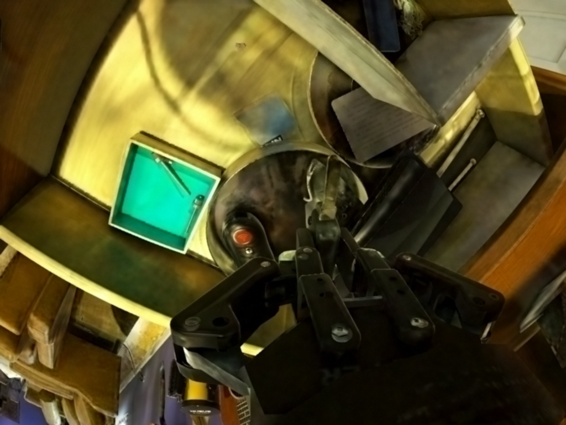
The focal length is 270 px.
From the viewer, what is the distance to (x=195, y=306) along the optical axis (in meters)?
0.09

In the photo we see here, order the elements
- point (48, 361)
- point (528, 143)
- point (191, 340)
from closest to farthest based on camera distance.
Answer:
1. point (191, 340)
2. point (528, 143)
3. point (48, 361)

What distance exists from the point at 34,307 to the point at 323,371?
4.136 feet

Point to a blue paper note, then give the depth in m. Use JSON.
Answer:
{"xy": [260, 120], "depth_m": 0.177}

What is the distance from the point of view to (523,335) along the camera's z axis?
0.24m

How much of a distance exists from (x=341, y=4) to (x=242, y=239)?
7.06 inches

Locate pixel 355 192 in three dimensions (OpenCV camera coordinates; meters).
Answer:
(0.061, -0.017, 0.221)

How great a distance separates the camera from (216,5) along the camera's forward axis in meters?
0.13

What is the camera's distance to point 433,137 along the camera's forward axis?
197mm

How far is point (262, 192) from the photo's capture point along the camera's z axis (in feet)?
0.68

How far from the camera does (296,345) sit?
0.07 metres

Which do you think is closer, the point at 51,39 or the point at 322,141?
the point at 51,39

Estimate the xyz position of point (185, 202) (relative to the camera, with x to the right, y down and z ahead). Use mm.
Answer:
(-75, -7, 201)

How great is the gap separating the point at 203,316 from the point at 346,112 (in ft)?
0.51

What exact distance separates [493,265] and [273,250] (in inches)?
6.90

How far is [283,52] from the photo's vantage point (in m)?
0.16

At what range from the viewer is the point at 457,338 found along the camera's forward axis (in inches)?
2.75

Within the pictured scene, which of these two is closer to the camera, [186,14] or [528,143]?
[186,14]
